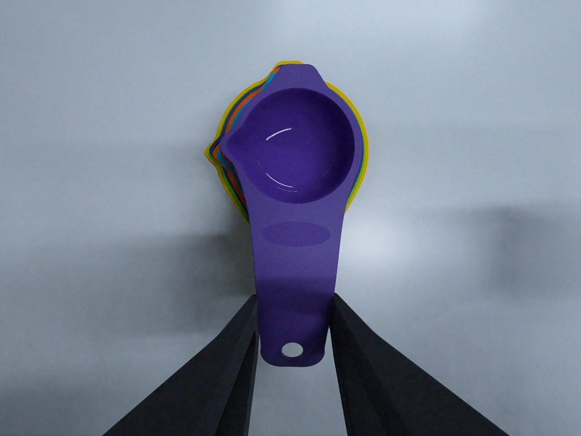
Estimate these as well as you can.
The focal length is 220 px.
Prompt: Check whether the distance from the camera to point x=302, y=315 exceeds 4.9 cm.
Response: Yes

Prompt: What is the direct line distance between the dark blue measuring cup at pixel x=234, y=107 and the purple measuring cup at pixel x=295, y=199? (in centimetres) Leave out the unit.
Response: 5.9

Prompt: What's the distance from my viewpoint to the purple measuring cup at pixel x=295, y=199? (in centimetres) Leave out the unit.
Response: 10.6

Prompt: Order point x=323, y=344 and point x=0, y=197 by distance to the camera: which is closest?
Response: point x=323, y=344

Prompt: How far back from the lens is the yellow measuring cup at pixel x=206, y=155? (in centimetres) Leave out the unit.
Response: 12.0

